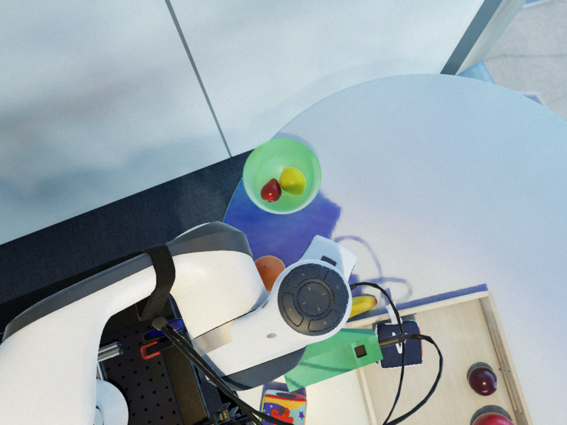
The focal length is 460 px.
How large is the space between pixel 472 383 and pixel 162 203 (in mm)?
1552

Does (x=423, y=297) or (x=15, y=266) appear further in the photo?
(x=15, y=266)

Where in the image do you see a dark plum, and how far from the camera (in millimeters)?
(479, 377), 820 millimeters

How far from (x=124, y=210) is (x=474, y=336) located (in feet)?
5.288

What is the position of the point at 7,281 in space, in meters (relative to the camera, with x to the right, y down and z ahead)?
(-1.185, 0.296, 1.991)

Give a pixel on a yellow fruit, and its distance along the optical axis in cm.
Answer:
(294,181), 89.8 cm

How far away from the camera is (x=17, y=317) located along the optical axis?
35.8cm

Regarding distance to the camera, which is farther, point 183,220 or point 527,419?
point 183,220

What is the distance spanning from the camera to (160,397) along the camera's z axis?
3.039 feet

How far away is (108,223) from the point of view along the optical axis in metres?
2.038

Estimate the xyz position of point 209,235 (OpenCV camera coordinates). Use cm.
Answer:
(-7.8, 2.4, 48.0)

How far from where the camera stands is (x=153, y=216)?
2040 millimetres

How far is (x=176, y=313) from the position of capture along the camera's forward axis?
1946mm

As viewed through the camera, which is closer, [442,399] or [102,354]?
[442,399]

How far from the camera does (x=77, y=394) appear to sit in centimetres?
33.1

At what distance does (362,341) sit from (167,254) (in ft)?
0.942

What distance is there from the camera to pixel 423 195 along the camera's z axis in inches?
37.25

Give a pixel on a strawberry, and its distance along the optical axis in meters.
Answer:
[269,188], 0.903 meters

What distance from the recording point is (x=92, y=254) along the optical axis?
2.009 meters

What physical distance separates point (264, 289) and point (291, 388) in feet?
0.552
